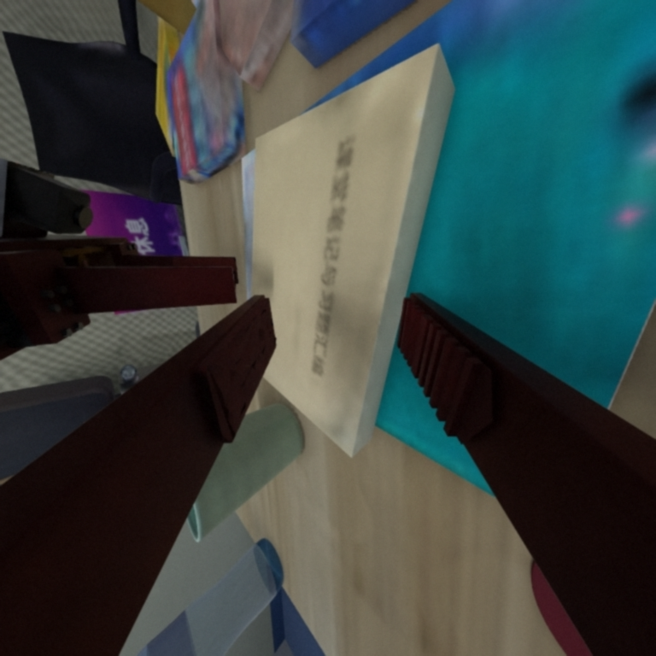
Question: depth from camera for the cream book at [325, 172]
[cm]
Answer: roughly 10.9 cm

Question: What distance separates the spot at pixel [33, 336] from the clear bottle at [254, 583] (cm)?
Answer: roughly 40.0 cm

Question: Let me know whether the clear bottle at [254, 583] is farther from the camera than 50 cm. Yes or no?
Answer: no

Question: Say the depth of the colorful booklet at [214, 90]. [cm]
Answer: roughly 21.1 cm

